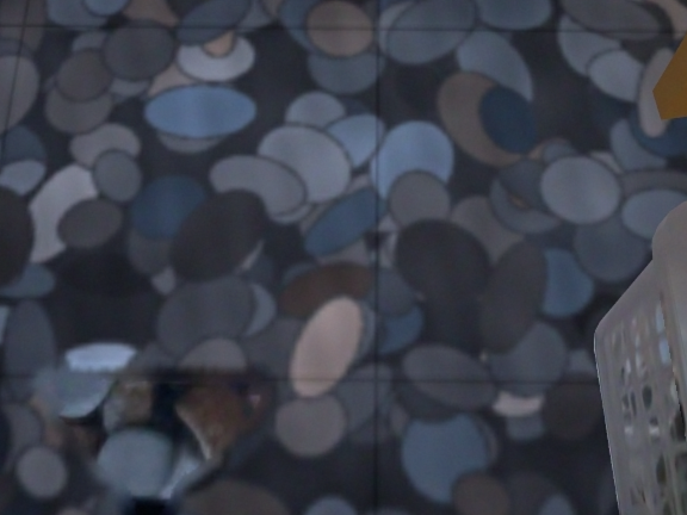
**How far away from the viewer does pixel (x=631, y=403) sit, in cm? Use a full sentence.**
From where the picture was taken, pixel (x=631, y=403) is about 48.8 centimeters away.

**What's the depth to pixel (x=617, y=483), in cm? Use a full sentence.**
From the viewpoint of this photo, pixel (x=617, y=483) is 52.5 centimeters away.

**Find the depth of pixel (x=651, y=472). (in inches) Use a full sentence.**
The camera is separated from pixel (x=651, y=472) by 18.1 inches.

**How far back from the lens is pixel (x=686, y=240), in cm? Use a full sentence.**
The range from the camera to pixel (x=686, y=240) is 40.5 centimeters.

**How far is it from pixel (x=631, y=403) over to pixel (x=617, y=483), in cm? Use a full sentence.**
From pixel (x=631, y=403) to pixel (x=617, y=483) it is 6.7 centimeters.

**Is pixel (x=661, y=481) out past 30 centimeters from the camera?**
Yes.

